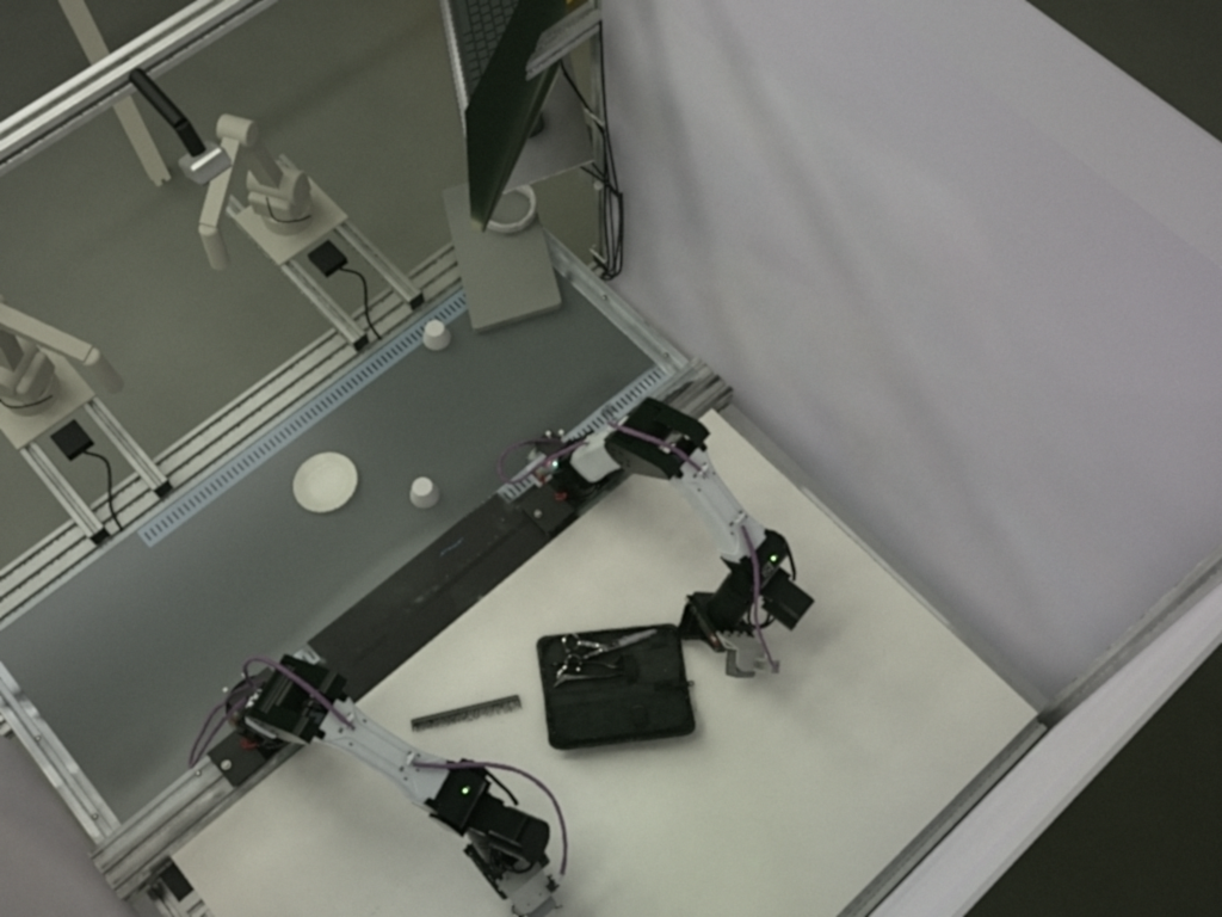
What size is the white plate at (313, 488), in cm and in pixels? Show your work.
Physical size ≈ 10.8 cm
Opposite edges: (293, 482), (356, 482)
Size in the image = 356 − 293 = 63 px
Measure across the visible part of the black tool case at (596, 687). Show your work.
Physical size ≈ 22.4 cm
Opposite edges: (543, 694), (687, 677)
Size in the image = √((687 − 543)² + (694 − 677)²) = 145 px
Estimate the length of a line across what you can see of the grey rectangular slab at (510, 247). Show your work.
Physical size ≈ 16.2 cm
Opposite edges: (457, 261), (545, 239)
Size in the image = √((545 − 457)² + (261 − 239)²) = 91 px
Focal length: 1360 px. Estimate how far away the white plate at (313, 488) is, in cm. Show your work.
Depth = focal length × physical size ÷ size in the image = 1360 × 10.8 ÷ 63 = 233.1 cm
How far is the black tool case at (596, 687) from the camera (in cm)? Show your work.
Depth = focal length × physical size ÷ size in the image = 1360 × 22.4 ÷ 145 = 210.1 cm
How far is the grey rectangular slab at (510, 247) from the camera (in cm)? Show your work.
Depth = focal length × physical size ÷ size in the image = 1360 × 16.2 ÷ 91 = 242.1 cm
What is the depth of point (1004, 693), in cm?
209.3
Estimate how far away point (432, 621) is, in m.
2.156
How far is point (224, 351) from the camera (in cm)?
324.5
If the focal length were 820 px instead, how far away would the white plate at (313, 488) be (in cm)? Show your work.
Depth = focal length × physical size ÷ size in the image = 820 × 10.8 ÷ 63 = 140.6 cm
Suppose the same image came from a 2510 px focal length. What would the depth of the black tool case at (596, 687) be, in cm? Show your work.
Depth = focal length × physical size ÷ size in the image = 2510 × 22.4 ÷ 145 = 387.8 cm
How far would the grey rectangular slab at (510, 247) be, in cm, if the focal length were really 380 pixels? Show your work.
Depth = focal length × physical size ÷ size in the image = 380 × 16.2 ÷ 91 = 67.6 cm
